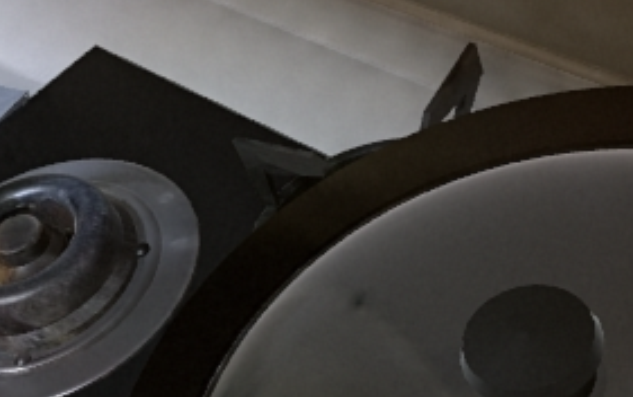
camera-nearest of the spot at pixel [530, 332] and the spot at pixel [12, 242] - The spot at pixel [530, 332]
the burner cap near [28, 235] → the burner ring near [88, 262] length - 2in
the burner cap near [28, 235] camera distance - 31in
farther from lens, the spot at pixel [350, 204] or the spot at pixel [59, 296] - The spot at pixel [59, 296]
depth of the spot at pixel [510, 346] - 17in
point-to-point distance the spot at pixel [350, 204]–the spot at pixel [59, 296] - 10in
deeper object, the spot at pixel [215, 298] vs the burner ring near [88, 262] - The burner ring near [88, 262]
depth to the spot at pixel [386, 174] - 23in
